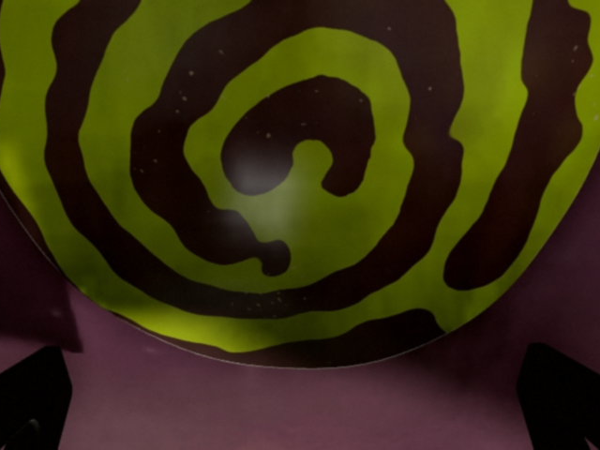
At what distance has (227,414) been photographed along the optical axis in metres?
0.129

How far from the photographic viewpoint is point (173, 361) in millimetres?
119

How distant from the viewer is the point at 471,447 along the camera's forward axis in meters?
0.138

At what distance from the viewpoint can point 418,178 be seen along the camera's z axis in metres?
0.089

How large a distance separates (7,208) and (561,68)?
0.103 m

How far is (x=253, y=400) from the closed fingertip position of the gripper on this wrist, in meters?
0.024

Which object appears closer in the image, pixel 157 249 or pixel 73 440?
pixel 157 249

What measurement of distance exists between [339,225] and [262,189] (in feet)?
0.053

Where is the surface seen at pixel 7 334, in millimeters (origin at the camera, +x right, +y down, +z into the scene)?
(-67, 25, 114)

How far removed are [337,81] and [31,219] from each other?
0.197 feet

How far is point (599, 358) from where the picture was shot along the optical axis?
4.85 inches

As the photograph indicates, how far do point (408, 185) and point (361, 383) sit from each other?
0.058 meters

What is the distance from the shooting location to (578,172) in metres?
0.090

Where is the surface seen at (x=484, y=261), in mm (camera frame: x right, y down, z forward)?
(36, 7, 98)

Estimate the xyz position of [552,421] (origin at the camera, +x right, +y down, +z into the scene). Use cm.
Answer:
(4.9, 3.8, 9.9)

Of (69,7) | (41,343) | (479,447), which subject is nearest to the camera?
(69,7)

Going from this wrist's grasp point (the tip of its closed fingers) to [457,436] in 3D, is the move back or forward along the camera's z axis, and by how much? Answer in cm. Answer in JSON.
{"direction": "forward", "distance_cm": 2.6}

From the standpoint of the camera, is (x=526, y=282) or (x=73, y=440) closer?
(x=526, y=282)

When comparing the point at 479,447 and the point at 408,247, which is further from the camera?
the point at 479,447

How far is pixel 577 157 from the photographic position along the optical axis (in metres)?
0.088

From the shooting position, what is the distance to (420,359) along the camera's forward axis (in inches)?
4.79

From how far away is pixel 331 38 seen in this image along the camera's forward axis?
0.077m

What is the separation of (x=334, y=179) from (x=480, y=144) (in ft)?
0.083

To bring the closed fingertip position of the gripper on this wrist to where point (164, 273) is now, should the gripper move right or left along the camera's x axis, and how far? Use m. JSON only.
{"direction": "left", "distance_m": 0.025}

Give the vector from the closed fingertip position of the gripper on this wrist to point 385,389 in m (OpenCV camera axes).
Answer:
(0.023, 0.010, 0.016)

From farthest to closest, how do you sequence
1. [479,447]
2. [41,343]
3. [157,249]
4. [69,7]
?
1. [479,447]
2. [41,343]
3. [157,249]
4. [69,7]
